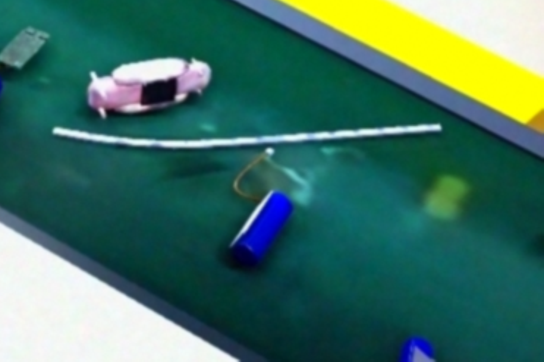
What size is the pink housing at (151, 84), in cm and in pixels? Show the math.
Real size ≈ 9.8 cm
Edge pixels: (86, 96), (210, 74)
Size in pixels = √((210 − 86)² + (96 − 74)²) = 126 px
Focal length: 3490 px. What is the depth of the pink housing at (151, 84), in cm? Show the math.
Distance = focal length × real size ÷ size in pixels = 3490 × 9.8 ÷ 126 = 271.4 cm
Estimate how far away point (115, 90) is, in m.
2.58
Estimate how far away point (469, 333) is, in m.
2.42
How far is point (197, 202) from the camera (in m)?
2.52
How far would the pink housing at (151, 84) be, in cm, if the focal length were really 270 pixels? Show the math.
Distance = focal length × real size ÷ size in pixels = 270 × 9.8 ÷ 126 = 21.0 cm
